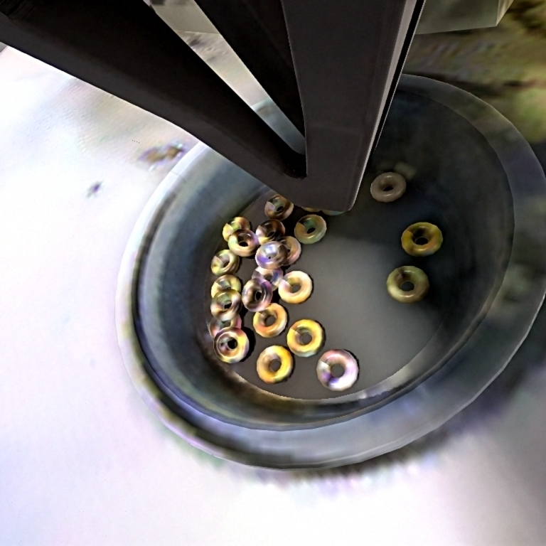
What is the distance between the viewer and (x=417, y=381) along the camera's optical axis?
0.07m

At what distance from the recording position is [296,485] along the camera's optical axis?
7.0 centimetres

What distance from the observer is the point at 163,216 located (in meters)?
0.12

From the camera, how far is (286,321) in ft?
0.36

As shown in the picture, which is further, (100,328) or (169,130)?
(169,130)

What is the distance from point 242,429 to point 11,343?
0.10 meters

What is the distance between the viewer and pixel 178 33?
0.19m

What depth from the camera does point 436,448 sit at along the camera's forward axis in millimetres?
63

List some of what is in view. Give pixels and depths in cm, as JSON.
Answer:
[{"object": "yellow ring", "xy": [417, 251], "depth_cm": 10.2}]

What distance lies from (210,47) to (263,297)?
0.13 m

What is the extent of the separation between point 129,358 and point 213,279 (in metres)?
0.04

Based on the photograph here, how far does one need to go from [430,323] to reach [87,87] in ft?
0.74

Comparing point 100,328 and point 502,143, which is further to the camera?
point 100,328

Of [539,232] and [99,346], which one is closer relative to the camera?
[539,232]

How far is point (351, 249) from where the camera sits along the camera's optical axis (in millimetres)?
115

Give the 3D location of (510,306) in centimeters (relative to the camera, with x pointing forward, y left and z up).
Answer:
(6.6, -4.4, -0.6)

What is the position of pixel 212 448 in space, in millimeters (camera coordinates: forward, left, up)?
(76, 13, -37)

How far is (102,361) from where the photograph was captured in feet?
0.34
